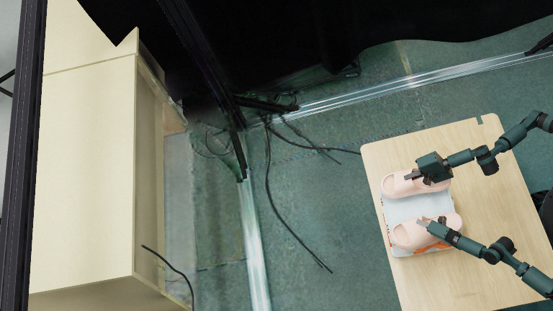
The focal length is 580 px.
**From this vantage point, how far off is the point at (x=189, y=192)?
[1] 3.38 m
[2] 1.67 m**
[1]

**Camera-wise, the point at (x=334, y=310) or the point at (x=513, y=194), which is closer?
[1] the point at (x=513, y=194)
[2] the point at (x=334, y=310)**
[1]

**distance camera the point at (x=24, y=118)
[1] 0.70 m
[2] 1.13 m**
[2]

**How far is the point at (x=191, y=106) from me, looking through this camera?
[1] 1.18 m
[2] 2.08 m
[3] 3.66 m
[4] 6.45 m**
[3]

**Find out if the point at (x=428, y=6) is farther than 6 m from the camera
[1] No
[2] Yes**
[1]

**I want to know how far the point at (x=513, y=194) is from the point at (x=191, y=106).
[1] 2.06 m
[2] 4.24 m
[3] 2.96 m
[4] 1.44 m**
[1]

